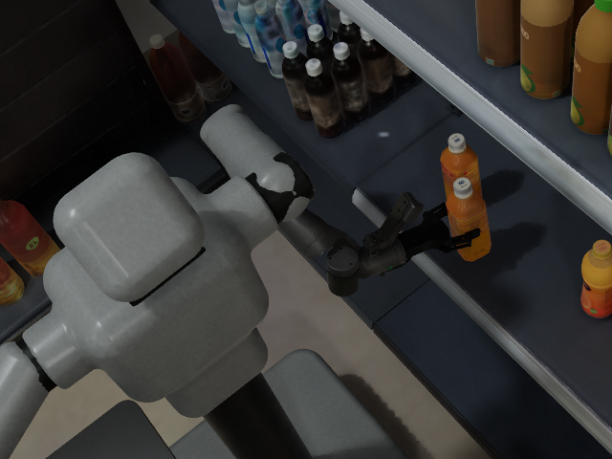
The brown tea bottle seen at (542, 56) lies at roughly one hundred twenty-one centimetres from the camera.
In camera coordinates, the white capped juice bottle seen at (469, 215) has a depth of one hundred seventy-nine centimetres.
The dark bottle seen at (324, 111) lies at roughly two hundred twelve centimetres from the camera.
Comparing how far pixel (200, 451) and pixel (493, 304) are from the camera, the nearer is pixel (493, 304).
